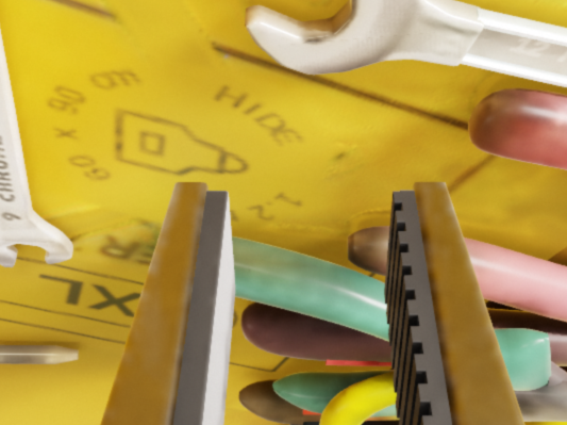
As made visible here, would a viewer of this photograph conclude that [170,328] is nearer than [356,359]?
Yes

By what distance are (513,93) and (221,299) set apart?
9.0 cm

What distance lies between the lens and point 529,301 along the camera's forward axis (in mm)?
227

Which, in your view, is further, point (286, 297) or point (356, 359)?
point (356, 359)

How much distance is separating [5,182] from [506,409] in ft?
0.47

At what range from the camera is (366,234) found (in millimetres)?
212

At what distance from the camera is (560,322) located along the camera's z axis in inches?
9.91

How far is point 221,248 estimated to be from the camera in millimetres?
109

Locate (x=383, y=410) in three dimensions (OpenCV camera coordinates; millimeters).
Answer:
(31, 62, 264)

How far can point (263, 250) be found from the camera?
8.39 inches

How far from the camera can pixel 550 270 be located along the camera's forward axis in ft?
0.74

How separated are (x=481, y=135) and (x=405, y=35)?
0.03 metres

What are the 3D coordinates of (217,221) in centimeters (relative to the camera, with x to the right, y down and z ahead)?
(-0.9, 0.1, 11.3)

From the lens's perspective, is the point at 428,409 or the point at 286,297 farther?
the point at 286,297

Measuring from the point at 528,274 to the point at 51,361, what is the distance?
0.15m

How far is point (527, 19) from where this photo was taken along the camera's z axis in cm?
15.8

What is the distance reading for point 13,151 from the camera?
0.616 ft
